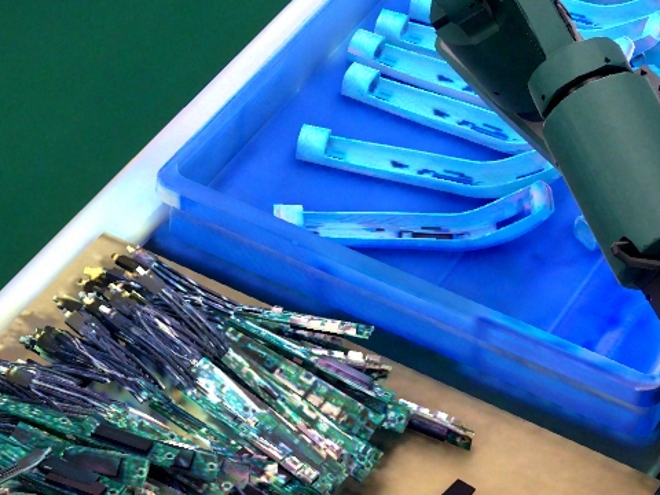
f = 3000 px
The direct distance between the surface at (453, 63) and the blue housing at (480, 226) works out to 0.12 m.
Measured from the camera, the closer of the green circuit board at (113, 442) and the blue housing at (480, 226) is the green circuit board.
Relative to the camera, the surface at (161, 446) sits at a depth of 1.48 m.
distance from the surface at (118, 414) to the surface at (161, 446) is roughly 0.03 m
